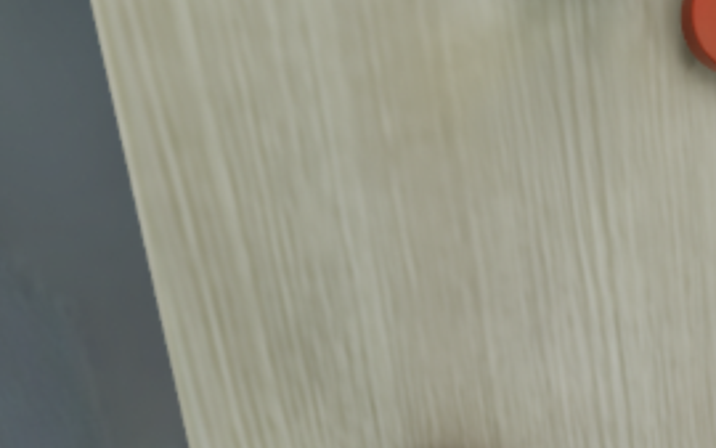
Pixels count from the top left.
distance from camera to the point at (515, 361):
0.208 metres
straight-line distance the point at (247, 173) to the point at (555, 398):
0.120 metres
viewer distance to the point at (460, 35):
0.194 metres
the point at (558, 263) distance from viewpoint:
0.201 metres
the point at (555, 398) distance from viewpoint:
0.208 metres
